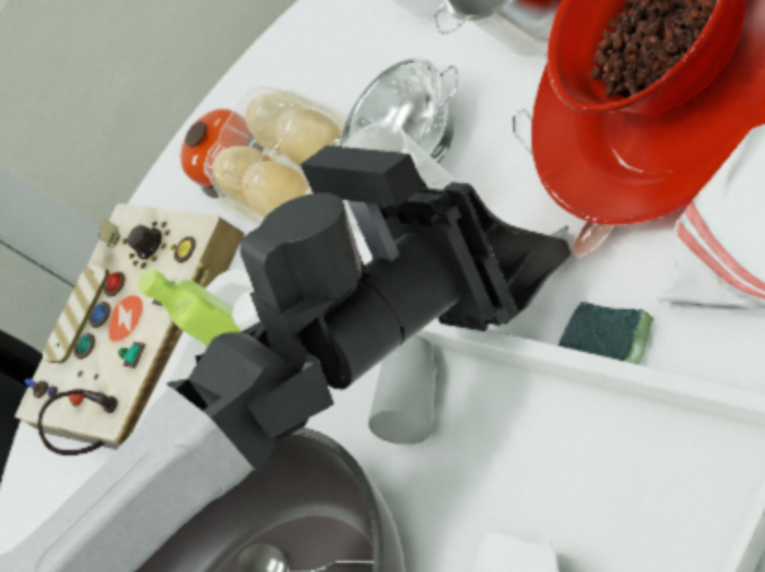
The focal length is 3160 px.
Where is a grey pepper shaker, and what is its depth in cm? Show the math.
Pixel: (401, 382)
Opposite edges: (376, 387), (433, 391)
Apparent size = sqrt((433 - 376)^2 + (391 - 387)^2) = 57 px
Actual size: about 3.9 cm
Distance = focal length * actual size / apparent size = 3160 * 3.9 / 57 = 216.2 cm
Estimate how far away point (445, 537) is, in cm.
211.8
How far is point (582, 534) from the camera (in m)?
2.024
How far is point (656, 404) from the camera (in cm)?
202.6
